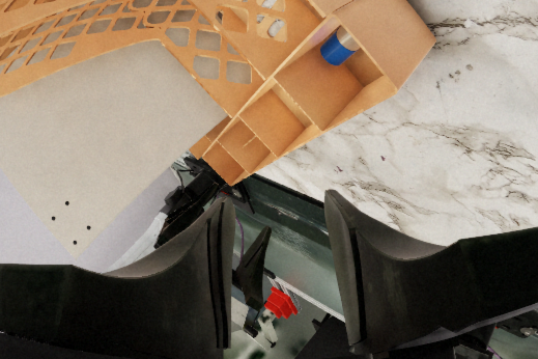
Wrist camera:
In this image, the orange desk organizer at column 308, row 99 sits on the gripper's right.
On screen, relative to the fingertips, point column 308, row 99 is higher.
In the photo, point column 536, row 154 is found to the right of the gripper.
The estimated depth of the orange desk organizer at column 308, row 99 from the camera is 23.5 cm.
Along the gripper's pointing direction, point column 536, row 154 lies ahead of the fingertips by 4.7 cm.
